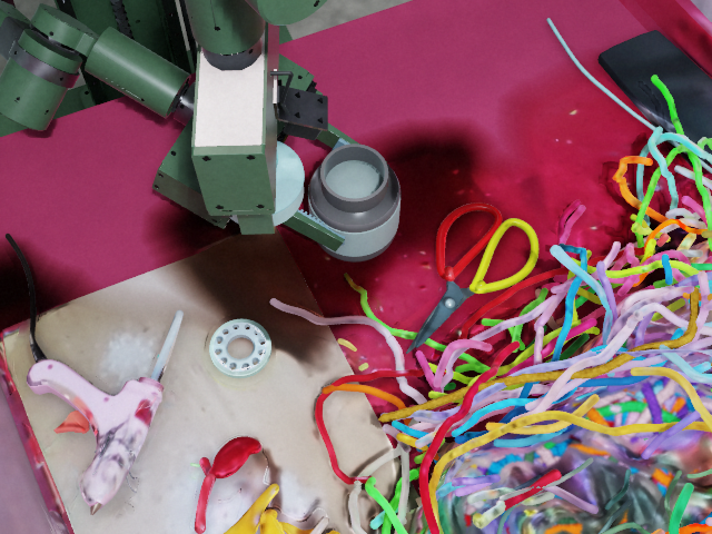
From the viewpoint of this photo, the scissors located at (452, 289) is 93.6 cm away.
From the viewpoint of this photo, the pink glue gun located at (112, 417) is 86.0 cm away.
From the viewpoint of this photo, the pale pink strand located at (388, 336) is 91.5 cm away.
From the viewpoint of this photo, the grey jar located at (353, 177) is 92.7 cm away.
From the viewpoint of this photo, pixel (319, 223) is 90.5 cm away.
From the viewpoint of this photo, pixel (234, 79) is 63.7 cm away.
